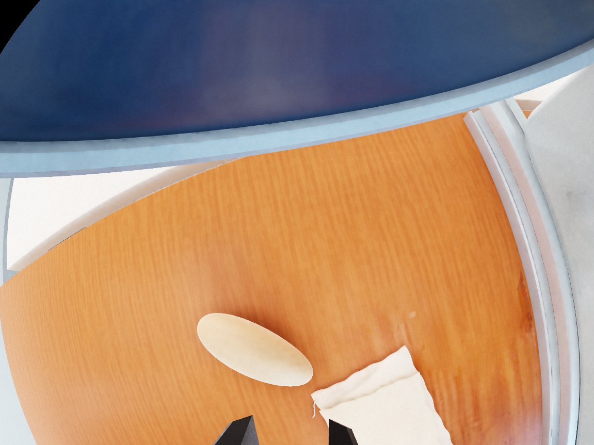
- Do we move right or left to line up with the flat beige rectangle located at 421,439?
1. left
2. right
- 2
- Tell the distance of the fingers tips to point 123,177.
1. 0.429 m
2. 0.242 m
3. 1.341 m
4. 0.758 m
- 2
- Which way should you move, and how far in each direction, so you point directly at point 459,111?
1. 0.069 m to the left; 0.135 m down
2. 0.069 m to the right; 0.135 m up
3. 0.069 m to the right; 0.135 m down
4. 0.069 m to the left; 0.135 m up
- 2
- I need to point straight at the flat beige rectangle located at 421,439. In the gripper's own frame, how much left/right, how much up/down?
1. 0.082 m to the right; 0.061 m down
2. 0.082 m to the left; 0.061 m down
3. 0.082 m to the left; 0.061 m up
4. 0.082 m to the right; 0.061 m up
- 1
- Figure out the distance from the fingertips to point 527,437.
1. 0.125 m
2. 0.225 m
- 2
